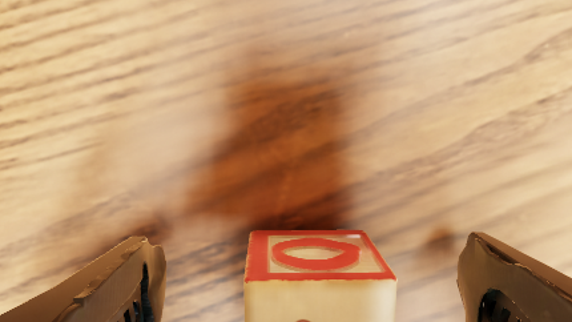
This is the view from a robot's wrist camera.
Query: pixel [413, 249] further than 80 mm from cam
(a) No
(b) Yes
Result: b
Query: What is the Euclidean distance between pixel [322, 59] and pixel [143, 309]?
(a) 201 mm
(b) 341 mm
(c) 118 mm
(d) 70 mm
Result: d
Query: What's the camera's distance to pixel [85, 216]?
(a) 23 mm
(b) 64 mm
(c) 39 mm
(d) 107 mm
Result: d
